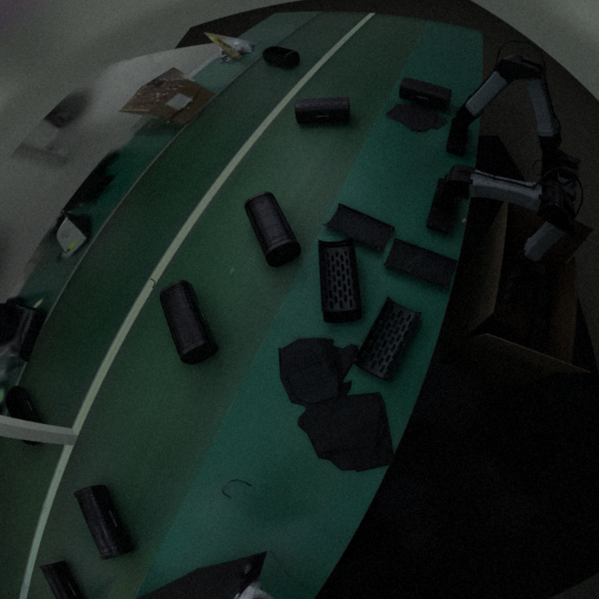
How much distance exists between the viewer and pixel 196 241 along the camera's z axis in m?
0.958

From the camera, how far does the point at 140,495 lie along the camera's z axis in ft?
2.189

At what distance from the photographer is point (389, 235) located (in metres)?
0.841

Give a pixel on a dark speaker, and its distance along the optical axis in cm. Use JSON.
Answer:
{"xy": [319, 113], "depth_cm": 103.2}

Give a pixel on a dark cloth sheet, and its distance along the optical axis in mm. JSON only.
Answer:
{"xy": [321, 362], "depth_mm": 735}

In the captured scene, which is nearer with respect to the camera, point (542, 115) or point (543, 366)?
point (542, 115)

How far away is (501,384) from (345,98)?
1.420 meters

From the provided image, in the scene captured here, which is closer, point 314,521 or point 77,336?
point 314,521

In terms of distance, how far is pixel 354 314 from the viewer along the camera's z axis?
744mm

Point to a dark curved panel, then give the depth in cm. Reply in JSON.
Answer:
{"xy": [361, 233], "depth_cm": 85.8}

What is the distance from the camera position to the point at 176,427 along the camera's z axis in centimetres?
73.4

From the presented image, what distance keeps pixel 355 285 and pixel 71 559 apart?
4.073 feet

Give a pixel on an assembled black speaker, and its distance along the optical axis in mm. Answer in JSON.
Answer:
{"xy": [188, 323], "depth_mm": 747}

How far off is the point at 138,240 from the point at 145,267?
13.6cm

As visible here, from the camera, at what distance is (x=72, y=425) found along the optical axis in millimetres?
775

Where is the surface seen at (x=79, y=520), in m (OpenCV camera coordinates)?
(-0.669, 0.692, 0.644)

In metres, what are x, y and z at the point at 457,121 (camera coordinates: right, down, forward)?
(0.533, -0.590, 0.856)

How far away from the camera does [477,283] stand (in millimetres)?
1076

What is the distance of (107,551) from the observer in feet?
1.738

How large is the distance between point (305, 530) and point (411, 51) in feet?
6.852

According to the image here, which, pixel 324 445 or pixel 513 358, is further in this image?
pixel 513 358

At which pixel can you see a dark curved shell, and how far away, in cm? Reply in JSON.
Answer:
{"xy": [366, 367], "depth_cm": 70.6}
